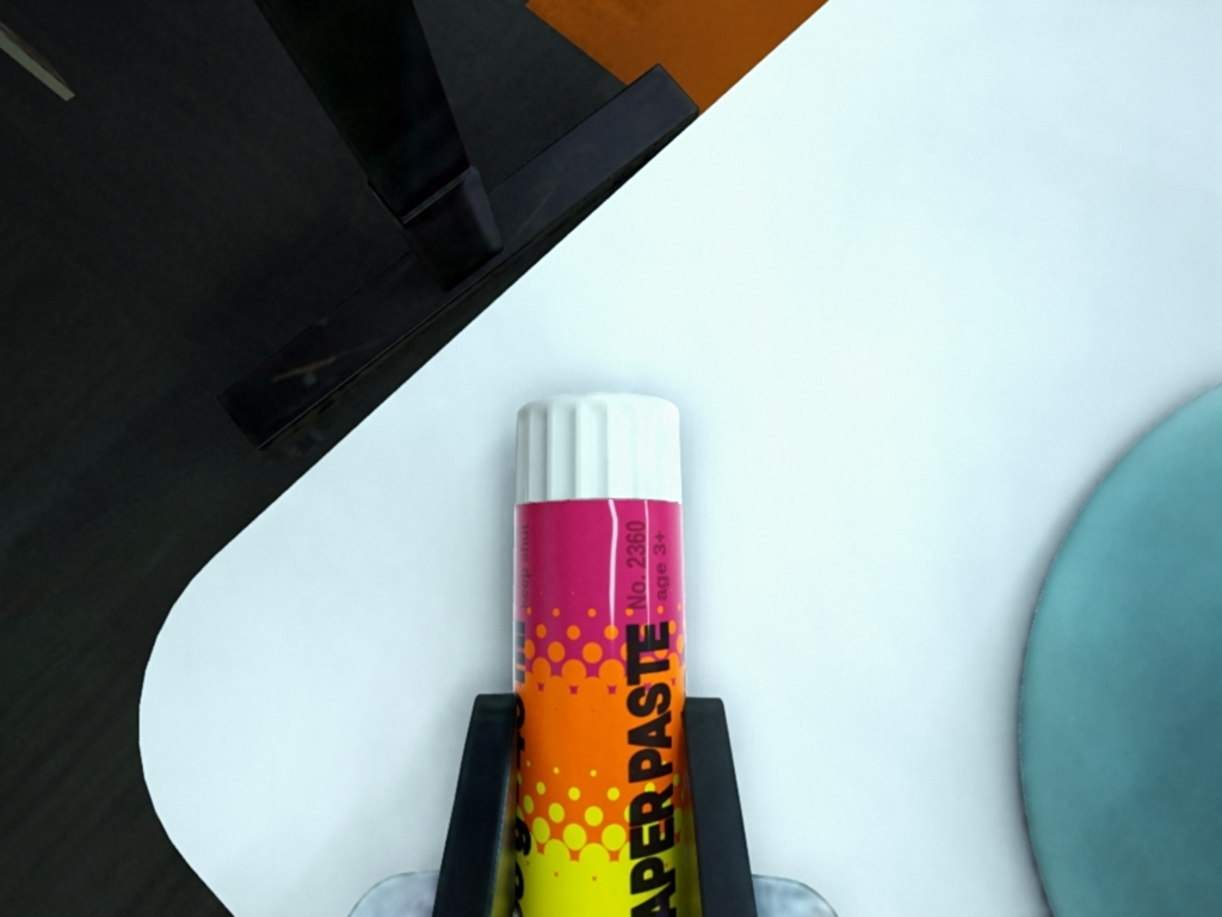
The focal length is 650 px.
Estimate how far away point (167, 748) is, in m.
0.125
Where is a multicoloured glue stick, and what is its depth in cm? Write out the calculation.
Location: (584, 714)
Endpoints: (513, 654), (686, 654)
Size in the image = 686 - 513 = 173 px
Actual size: about 2.8 cm
Depth = focal length * actual size / size in the image = 650 * 2.8 / 173 = 10.5 cm
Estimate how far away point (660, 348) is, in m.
0.136
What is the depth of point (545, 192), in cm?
70.9
